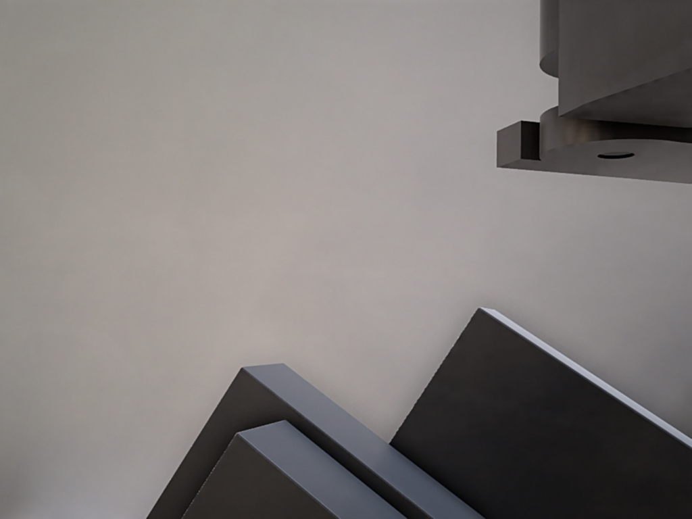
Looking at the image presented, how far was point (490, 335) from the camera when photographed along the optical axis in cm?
13.4

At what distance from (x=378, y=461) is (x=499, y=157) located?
69mm

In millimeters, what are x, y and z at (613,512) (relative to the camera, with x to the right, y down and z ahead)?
(43, 40, 125)

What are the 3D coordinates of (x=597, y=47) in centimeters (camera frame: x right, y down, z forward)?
(1.7, -1.4, 5.3)

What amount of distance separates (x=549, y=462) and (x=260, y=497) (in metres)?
0.05

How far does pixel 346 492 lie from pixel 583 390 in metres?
0.04

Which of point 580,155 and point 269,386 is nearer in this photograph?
point 580,155

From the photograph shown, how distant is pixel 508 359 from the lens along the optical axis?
133 mm

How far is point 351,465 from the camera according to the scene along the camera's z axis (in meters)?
0.12

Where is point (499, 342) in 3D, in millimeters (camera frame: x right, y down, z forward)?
(26, 14, 133)

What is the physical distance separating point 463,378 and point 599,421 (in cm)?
2.3

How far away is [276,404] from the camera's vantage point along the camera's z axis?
12.7cm

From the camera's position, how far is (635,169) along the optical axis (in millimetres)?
72

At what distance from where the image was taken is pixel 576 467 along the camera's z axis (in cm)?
12.8

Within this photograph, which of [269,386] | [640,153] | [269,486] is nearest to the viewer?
[640,153]

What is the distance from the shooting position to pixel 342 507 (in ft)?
0.35

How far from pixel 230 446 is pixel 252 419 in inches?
0.71

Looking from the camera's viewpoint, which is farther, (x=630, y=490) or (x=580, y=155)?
(x=630, y=490)

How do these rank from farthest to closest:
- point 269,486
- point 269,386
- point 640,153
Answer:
point 269,386, point 269,486, point 640,153

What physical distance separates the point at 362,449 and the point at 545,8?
0.08 meters

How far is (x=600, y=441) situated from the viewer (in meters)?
0.13

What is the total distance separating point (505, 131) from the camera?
71 mm

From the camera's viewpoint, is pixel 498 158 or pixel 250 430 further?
pixel 250 430
